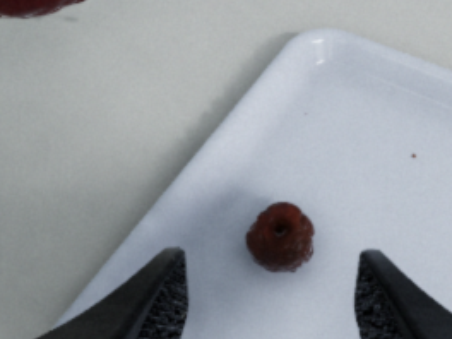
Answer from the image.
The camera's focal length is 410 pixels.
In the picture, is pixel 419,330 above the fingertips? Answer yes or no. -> No.
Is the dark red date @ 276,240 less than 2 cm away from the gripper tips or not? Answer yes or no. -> No.
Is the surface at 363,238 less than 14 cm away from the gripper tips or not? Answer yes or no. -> Yes.
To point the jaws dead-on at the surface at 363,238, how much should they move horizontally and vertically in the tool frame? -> Right by 3.9 cm, down by 1.9 cm.
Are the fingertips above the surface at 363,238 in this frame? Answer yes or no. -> No.
